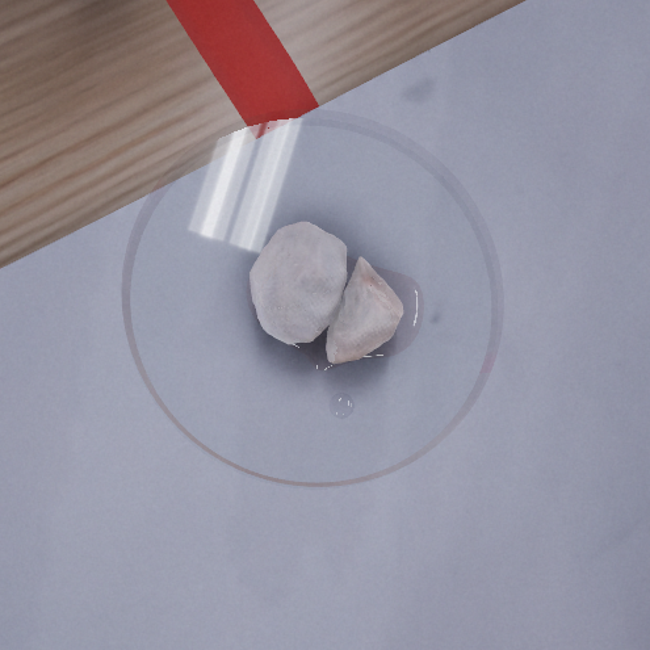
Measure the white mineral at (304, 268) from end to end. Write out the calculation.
Physical span ≈ 2.6 cm
Edges: (271, 335), (323, 231)
Span in the image = √((323 − 271)² + (335 − 231)²) = 116 px
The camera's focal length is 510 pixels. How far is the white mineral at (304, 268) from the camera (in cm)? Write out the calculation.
Distance from the camera = focal length × physical span ÷ span in the image = 510 × 2.6 ÷ 116 = 11.4 cm
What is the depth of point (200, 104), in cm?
13.1
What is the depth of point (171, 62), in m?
0.130
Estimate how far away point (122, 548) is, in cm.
11.8
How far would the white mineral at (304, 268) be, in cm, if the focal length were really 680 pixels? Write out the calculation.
Distance from the camera = focal length × physical span ÷ span in the image = 680 × 2.6 ÷ 116 = 15.2 cm
